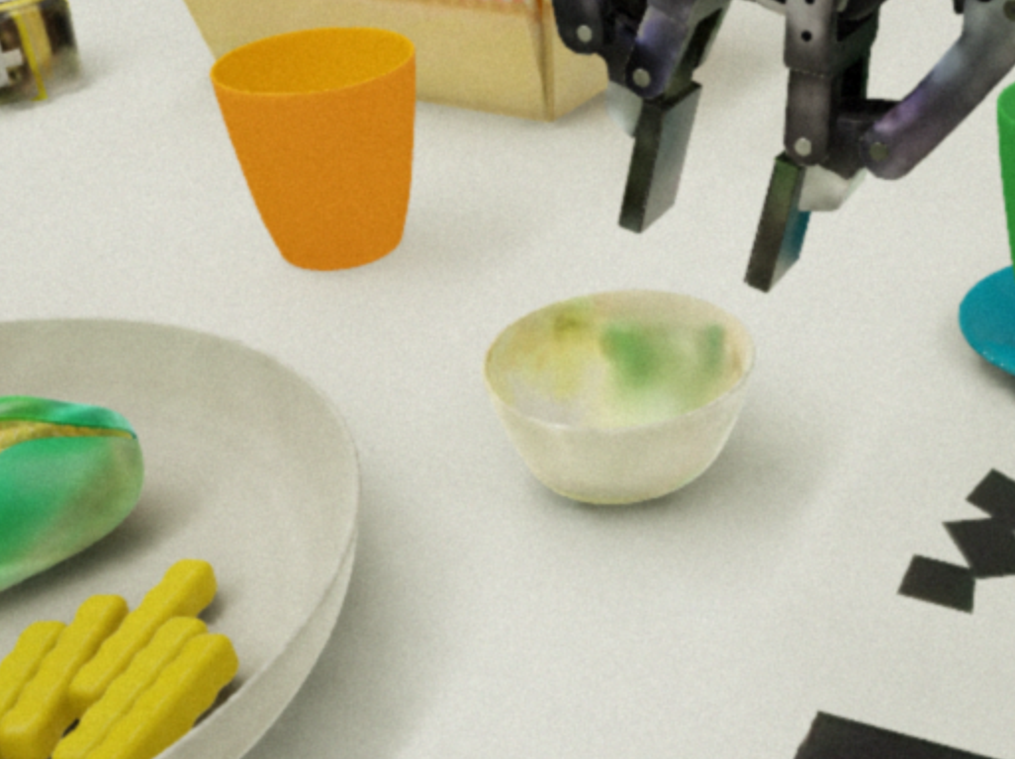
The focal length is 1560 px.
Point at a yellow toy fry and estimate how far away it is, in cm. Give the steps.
Pixel: (183, 580)
Edges: (71, 703), (209, 565)
Size in pixels = √((209 - 71)² + (703 - 565)²) = 195 px
Actual size ≈ 5.2 cm
Distance = focal length · actual size / size in pixels = 1560 · 5.2 / 195 = 41.6 cm
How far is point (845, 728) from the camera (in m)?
0.370
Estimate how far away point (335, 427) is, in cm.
44.4
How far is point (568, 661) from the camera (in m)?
0.398
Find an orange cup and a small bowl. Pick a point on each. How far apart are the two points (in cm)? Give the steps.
Orange cup: pixel (305, 174), depth ≈ 58.3 cm
Small bowl: pixel (604, 368), depth ≈ 50.0 cm
Gap across the image ≈ 13.0 cm
Depth gap = 58.3 - 50.0 = 8.3 cm
Distance = √(gap across the image² + depth gap²) = √(13.0² + 8.3²) = 15.4 cm
